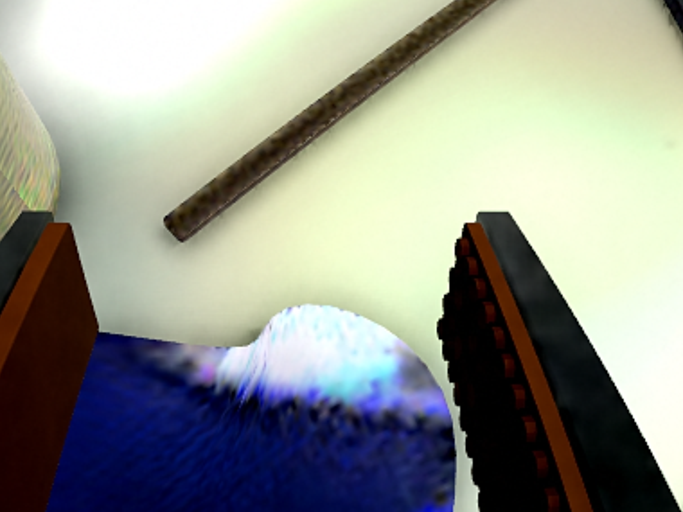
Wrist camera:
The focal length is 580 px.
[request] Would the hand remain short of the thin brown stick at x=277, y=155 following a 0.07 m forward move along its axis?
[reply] yes
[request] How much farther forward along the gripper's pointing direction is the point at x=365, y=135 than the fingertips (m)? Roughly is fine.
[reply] about 0.11 m
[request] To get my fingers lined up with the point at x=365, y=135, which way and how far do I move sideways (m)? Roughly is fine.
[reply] right by 0.03 m
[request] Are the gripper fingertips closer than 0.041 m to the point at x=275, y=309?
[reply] no
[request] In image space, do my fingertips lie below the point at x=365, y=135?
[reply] yes
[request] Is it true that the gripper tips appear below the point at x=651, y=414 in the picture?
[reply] no
